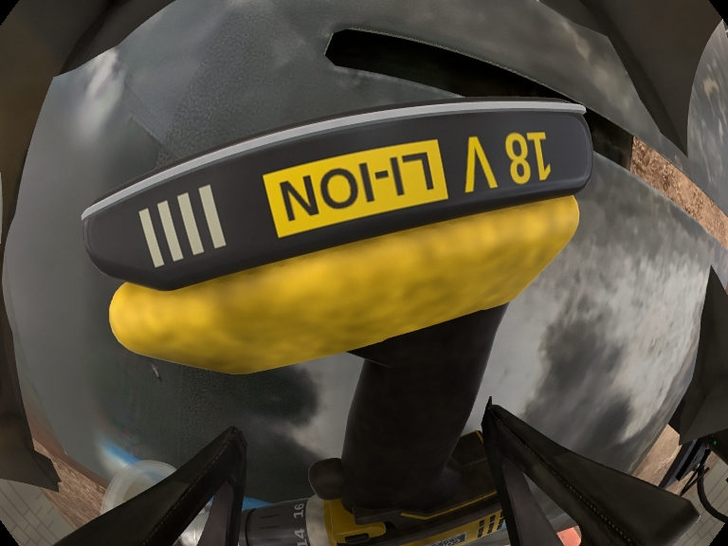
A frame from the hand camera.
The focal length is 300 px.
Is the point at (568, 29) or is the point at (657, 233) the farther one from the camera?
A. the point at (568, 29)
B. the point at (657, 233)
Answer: B
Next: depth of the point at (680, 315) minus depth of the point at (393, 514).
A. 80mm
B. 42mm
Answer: B
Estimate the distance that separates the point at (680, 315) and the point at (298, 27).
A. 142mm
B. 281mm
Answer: B
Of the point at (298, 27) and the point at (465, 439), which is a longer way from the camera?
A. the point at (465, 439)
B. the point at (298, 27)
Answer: A
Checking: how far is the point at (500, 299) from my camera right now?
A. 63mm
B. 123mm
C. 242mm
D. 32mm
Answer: A
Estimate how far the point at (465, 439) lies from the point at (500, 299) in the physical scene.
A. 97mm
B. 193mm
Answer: A
